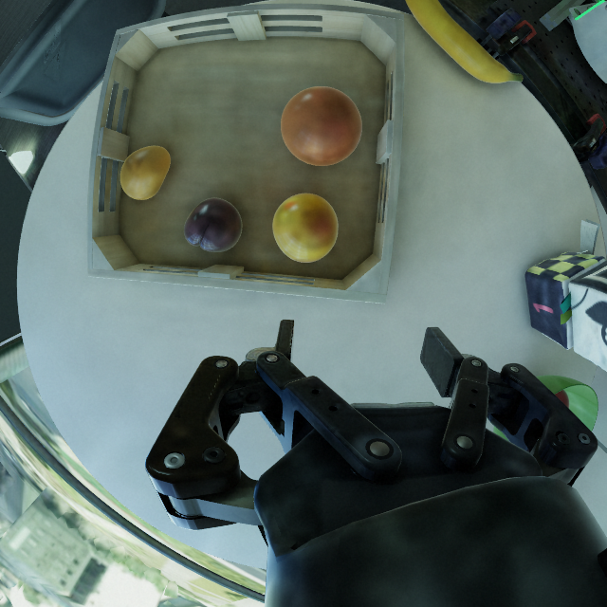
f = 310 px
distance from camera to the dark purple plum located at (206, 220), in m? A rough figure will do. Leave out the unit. 0.25
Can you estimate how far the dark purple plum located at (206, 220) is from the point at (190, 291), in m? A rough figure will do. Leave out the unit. 0.11
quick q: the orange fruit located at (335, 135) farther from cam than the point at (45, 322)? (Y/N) N
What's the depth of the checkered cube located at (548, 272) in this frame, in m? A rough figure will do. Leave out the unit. 0.25
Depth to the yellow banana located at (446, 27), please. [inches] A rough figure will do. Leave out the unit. 8
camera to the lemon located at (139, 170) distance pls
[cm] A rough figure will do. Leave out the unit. 25
